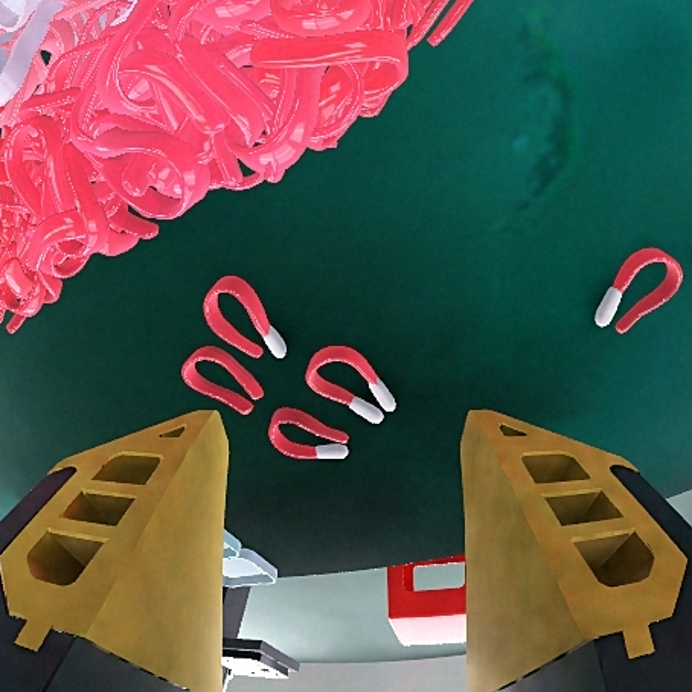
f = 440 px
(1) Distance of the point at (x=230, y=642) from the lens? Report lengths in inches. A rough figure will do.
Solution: 15 inches
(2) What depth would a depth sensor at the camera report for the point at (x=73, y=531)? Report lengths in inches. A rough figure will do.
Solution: 2 inches
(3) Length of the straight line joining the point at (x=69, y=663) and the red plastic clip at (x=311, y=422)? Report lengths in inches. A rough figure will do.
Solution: 6 inches
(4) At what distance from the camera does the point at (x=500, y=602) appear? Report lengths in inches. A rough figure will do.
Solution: 2 inches
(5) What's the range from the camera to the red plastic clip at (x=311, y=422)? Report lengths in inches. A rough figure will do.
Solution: 7 inches
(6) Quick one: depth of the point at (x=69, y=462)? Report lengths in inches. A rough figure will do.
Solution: 3 inches
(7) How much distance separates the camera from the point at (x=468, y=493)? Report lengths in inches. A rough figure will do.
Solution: 3 inches
